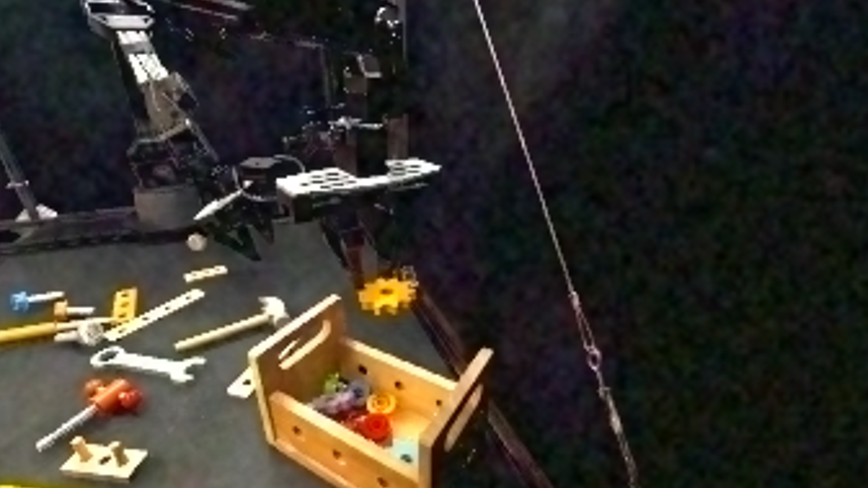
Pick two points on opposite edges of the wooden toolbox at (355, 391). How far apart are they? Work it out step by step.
Real span: about 24.4 cm
Opposite edges: (263, 343), (477, 456)
Span in the image = sqrt((477 - 263)^2 + (456 - 343)^2) = 242 px
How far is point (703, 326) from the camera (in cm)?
22.7
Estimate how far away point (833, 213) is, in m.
0.166
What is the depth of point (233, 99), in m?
1.048
